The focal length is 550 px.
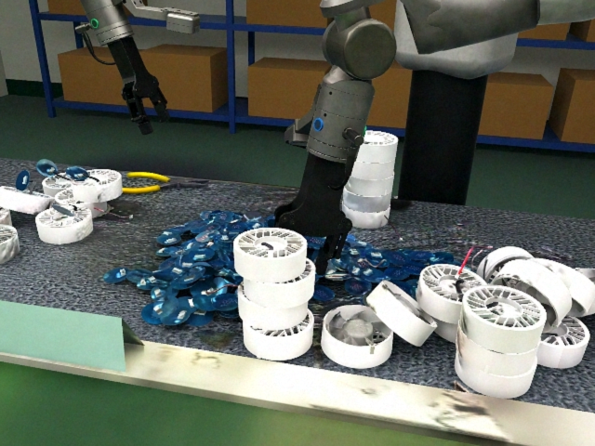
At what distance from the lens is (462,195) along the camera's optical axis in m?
1.019

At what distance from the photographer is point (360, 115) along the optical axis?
0.569m

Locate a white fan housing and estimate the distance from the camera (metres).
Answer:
(28,202), 0.801 metres

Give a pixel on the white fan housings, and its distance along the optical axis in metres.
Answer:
[361,173], 0.805 metres

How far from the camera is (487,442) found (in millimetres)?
478

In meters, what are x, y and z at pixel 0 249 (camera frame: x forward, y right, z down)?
(0.713, -0.386, 0.034)

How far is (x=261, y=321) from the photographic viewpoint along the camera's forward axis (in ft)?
1.827

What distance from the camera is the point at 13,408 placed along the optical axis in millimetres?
505

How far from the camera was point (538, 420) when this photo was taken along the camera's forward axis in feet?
1.627

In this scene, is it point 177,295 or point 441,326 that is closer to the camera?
point 441,326

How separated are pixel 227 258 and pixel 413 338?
255mm

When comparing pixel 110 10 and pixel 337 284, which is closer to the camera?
pixel 337 284

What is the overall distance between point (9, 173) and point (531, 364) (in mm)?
926

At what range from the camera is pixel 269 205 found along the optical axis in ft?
2.993

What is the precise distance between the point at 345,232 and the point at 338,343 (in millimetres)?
146

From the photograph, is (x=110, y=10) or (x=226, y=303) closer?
(x=226, y=303)

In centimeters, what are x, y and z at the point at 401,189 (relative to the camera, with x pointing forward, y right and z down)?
(105.1, 19.8, -6.5)

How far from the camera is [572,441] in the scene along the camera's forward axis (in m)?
0.475

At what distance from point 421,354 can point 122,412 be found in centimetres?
30.3
